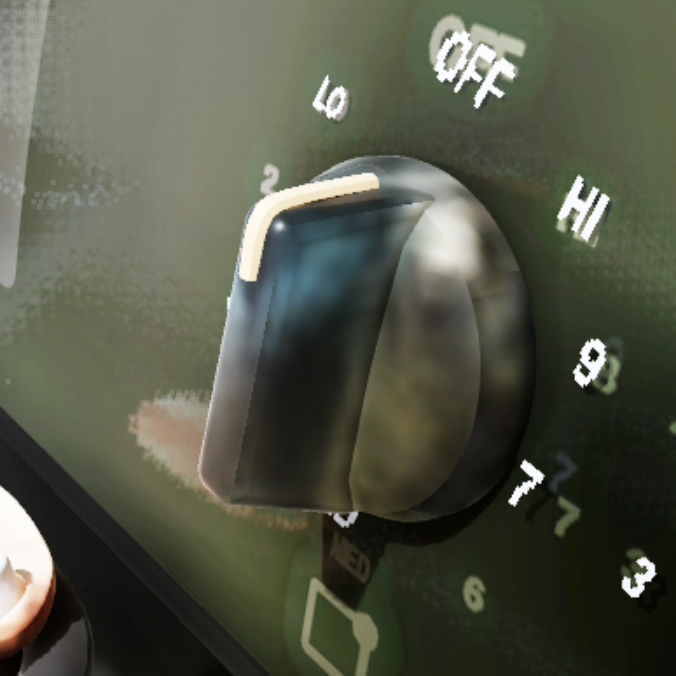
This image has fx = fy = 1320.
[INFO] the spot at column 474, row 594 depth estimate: 175 millimeters
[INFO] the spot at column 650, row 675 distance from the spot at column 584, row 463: 25 millimeters
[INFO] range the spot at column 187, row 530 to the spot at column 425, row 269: 86 millimeters
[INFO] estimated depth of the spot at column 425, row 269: 161 millimeters
